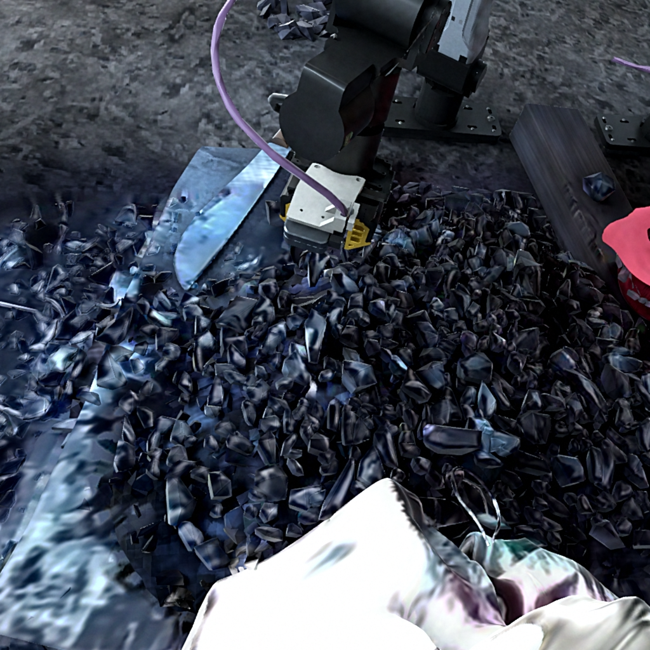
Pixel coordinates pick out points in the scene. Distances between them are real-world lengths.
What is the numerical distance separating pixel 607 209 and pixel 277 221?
1.424 feet

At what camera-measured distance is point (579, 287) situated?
76.5 centimetres

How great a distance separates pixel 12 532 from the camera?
0.596m

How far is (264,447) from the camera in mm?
557

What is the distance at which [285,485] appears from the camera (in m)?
0.555

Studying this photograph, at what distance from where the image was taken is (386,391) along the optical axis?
25.39 inches

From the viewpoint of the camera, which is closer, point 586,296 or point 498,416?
point 498,416

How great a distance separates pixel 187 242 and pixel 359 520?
16.41 inches

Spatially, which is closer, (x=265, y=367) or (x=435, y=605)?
(x=435, y=605)

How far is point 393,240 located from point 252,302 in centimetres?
20.9

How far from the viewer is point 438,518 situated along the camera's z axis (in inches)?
22.48

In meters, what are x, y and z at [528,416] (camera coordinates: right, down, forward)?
(0.199, 0.090, 0.634)

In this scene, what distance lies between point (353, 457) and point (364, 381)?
69 millimetres

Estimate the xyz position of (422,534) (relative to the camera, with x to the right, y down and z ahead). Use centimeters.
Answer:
(7.5, 16.1, 49.9)

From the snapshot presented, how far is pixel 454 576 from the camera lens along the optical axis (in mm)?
501

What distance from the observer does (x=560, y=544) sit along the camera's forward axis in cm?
63.8

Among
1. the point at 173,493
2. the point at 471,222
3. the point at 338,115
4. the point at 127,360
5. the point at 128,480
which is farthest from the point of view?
the point at 471,222

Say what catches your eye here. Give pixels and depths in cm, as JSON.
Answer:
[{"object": "blade", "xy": [219, 211], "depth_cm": 82.0}]
